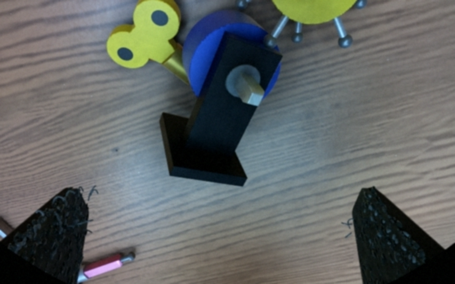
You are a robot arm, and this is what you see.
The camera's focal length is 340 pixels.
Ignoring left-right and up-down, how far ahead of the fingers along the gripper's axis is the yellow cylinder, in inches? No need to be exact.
About 3 in.
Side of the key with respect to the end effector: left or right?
Left.
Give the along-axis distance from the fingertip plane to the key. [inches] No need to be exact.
About 4 in.
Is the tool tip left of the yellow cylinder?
Yes.
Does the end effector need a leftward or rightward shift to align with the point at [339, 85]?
Right.
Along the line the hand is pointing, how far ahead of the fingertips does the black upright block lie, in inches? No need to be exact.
About 3 in.
